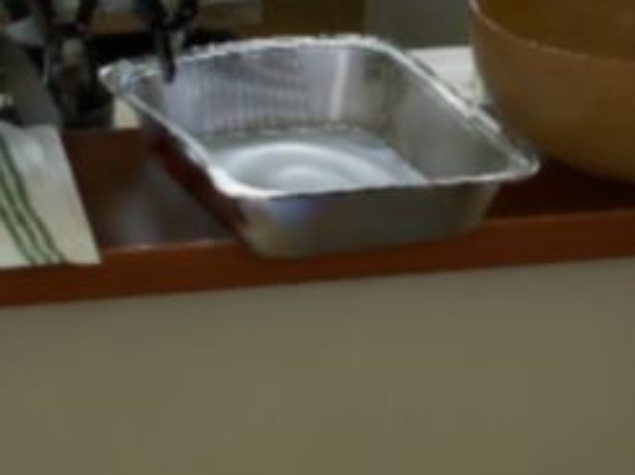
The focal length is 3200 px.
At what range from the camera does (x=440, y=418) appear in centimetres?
261.0

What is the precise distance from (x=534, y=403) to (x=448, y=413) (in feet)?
0.243

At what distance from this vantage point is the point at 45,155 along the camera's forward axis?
257.5 cm

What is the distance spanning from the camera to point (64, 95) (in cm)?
263.4

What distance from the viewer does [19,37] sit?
9.220ft

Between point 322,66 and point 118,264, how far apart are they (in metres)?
0.335

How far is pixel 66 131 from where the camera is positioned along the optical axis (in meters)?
2.683

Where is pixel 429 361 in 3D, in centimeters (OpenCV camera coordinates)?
(9.1, 10.0, 258.6)

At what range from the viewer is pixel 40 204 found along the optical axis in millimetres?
2464

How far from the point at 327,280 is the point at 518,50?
23.4 cm

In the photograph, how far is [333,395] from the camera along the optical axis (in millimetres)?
2575

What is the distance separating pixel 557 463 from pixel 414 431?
5.26 inches

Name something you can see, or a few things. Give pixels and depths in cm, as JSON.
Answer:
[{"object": "large wooden bowl", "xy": [631, 108], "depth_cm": 246.6}, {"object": "large foil tray", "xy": [265, 121], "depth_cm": 265.2}]

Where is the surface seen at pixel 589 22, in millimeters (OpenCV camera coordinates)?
(230, -182, 2712)

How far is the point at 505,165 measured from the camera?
246.4 cm
